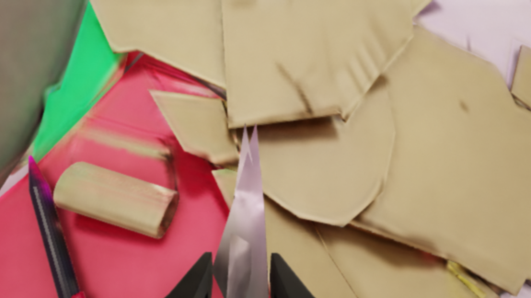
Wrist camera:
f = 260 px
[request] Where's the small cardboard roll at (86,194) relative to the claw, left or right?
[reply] Left
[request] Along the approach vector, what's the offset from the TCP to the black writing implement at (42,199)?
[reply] About 6.2cm
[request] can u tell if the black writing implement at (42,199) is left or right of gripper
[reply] Left
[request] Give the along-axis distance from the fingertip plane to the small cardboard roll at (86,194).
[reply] About 5.7cm
